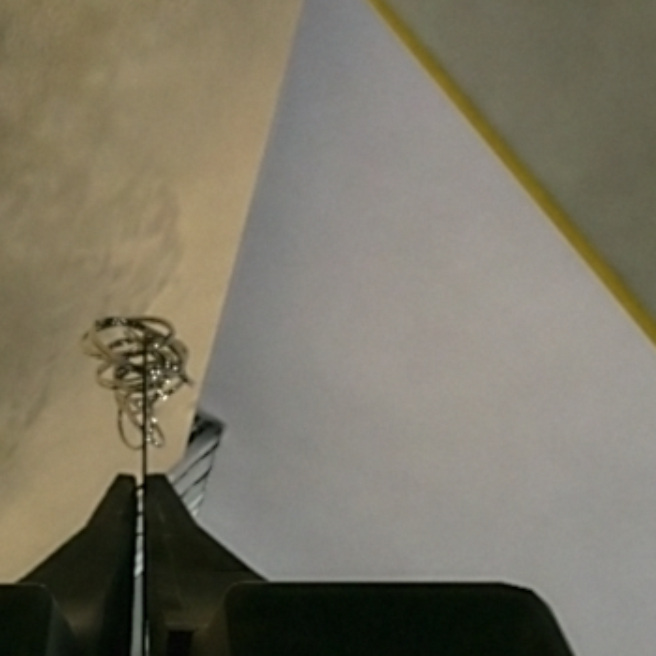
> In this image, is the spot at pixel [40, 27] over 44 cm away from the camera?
no
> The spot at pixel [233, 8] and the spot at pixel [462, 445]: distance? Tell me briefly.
30.2 cm
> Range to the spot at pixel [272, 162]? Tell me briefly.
About 43.3 cm.
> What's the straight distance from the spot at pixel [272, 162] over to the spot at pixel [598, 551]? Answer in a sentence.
I get 32.1 cm.
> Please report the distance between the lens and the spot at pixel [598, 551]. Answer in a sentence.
That's 44.0 cm.
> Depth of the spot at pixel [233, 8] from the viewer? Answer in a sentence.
I'd say 27.9 cm.
